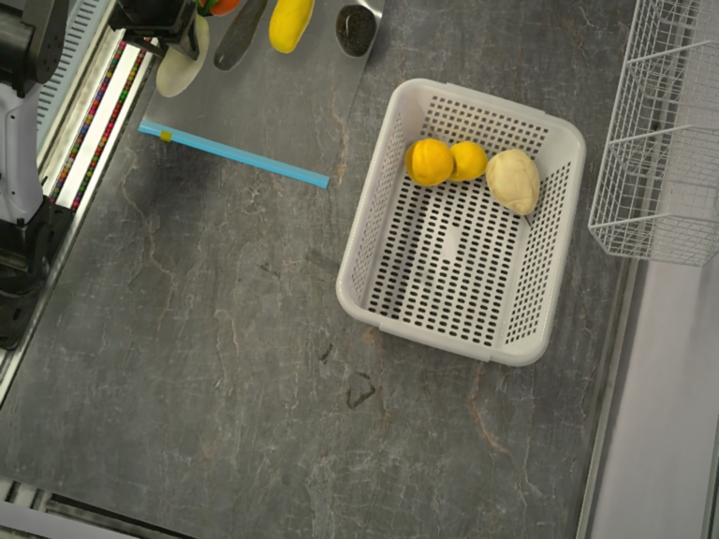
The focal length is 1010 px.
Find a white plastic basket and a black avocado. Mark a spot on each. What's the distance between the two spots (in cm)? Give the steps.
White plastic basket: at (559, 141), depth ≈ 136.0 cm
Black avocado: at (355, 26), depth ≈ 141.8 cm
Offset across the image ≈ 32.1 cm
Depth offset = 141.8 - 136.0 = 5.8 cm
Straight-line distance = √(offset across the image² + depth offset²) = √(32.1² + 5.8²) = 32.6 cm
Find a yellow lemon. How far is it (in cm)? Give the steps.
Position in the image: (464, 167)
Edge pixels: (467, 180), (469, 141)
Size in pixels = √((469 - 467)² + (180 - 141)²) = 39 px
True size ≈ 5.3 cm
Distance from the camera = focal length · true size / size in pixels = 1010 · 5.3 / 39 = 137.3 cm
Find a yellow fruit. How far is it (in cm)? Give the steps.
Position in the image: (423, 170)
Edge pixels: (405, 167), (452, 157)
Size in pixels = √((452 - 405)² + (167 - 157)²) = 48 px
True size ≈ 6.4 cm
Distance from the camera = focal length · true size / size in pixels = 1010 · 6.4 / 48 = 134.7 cm
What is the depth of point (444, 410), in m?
1.298
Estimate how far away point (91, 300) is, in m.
1.291
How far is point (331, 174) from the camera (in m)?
1.396
